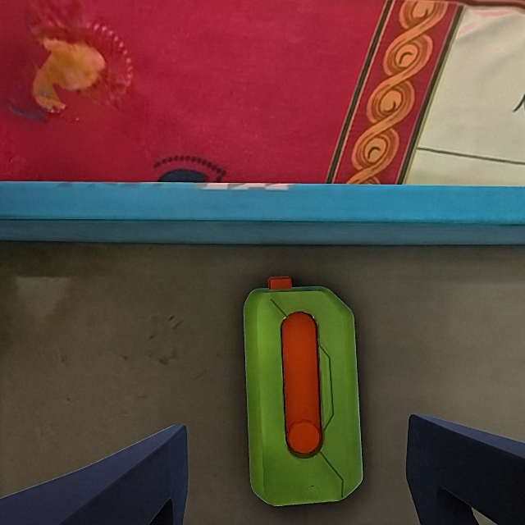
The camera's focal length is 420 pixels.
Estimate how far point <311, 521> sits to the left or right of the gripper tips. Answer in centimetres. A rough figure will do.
Looks like 1 centimetre right.
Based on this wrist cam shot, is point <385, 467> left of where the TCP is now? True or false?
false
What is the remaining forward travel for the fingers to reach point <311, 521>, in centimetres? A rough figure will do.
6 centimetres from the fingertips.
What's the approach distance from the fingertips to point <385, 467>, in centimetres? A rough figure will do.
Looks like 6 centimetres.
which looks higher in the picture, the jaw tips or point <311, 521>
The jaw tips are higher in the picture.
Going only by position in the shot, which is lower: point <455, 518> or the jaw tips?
Point <455, 518> is lower in the shot.
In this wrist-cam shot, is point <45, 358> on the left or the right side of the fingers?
Confirmed: left.
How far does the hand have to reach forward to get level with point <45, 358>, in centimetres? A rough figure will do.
I'd say 7 centimetres.
